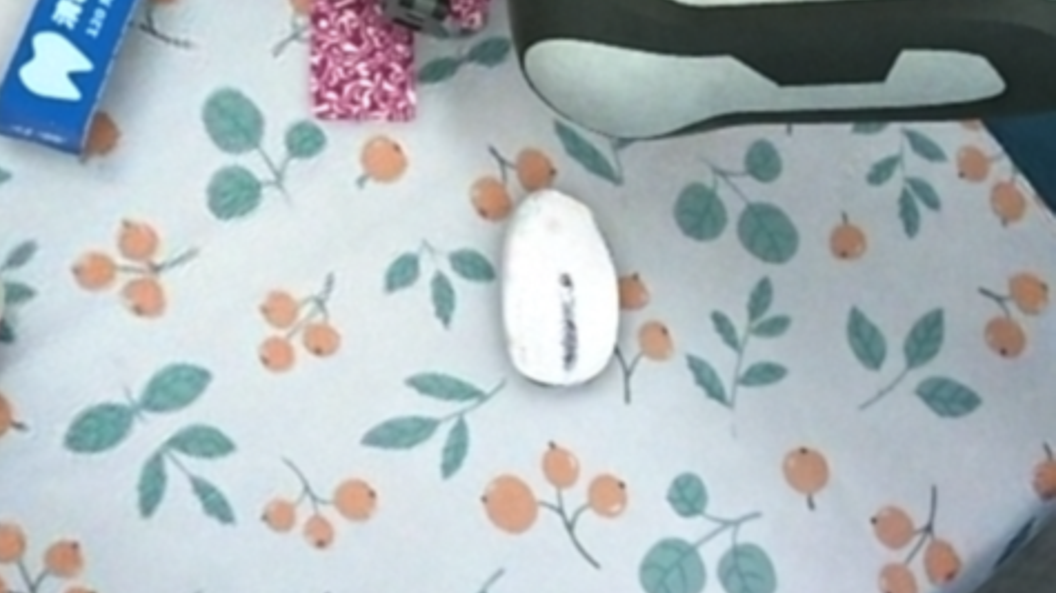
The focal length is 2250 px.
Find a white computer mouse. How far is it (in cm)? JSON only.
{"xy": [541, 260], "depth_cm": 116.9}
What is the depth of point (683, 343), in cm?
119.8
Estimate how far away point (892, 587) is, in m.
1.17
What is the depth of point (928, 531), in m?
1.19
